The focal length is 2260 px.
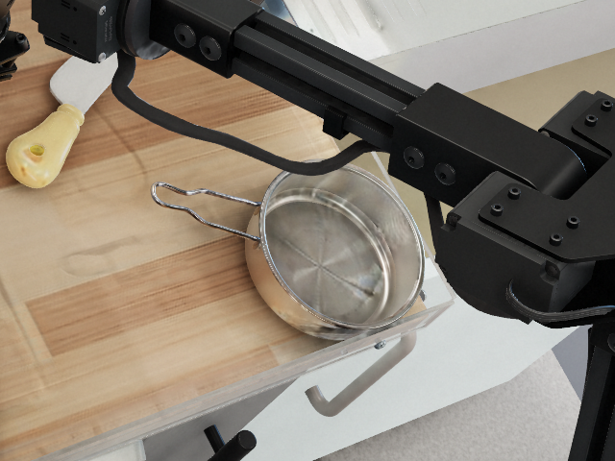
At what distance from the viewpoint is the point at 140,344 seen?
3.638 feet

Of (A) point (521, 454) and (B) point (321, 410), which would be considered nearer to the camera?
(B) point (321, 410)

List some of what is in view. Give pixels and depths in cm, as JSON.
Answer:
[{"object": "silver metal pot", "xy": [339, 278], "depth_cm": 118.4}, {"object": "yellow handled knife", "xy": [68, 86], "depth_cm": 115.5}]

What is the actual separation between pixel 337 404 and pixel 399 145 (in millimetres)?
600

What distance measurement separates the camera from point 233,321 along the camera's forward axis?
114.1 centimetres

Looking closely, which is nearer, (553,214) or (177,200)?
(553,214)

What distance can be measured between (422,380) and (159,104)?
1.667ft

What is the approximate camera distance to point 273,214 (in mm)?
1183

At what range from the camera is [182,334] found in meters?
1.123

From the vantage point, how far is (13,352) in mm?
1074

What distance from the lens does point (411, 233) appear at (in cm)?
118.6

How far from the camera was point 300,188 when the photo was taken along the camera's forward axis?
1.194 metres

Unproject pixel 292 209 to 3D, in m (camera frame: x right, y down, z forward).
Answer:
(-0.008, -0.011, 1.190)

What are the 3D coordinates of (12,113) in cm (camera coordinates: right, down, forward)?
(-14.8, -5.9, 113.8)

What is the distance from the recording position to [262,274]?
3.758 ft

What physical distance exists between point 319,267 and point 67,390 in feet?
0.553

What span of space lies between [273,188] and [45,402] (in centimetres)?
17.1

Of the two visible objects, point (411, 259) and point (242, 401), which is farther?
point (242, 401)
